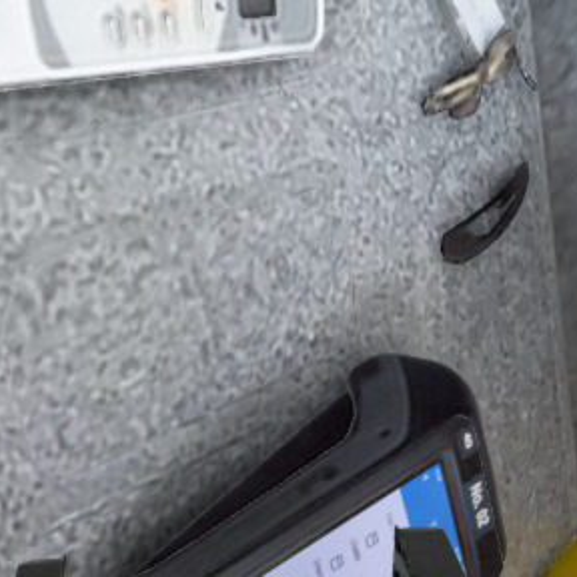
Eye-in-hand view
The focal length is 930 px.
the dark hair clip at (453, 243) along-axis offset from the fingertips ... 21.5 cm
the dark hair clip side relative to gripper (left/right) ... right
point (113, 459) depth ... 28.6 cm
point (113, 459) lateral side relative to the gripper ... left
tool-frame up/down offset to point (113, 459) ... down 4.7 cm
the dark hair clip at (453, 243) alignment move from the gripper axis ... right 10.9 cm, then down 2.2 cm
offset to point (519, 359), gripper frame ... right 15.4 cm, then down 9.0 cm, then forward 23.8 cm
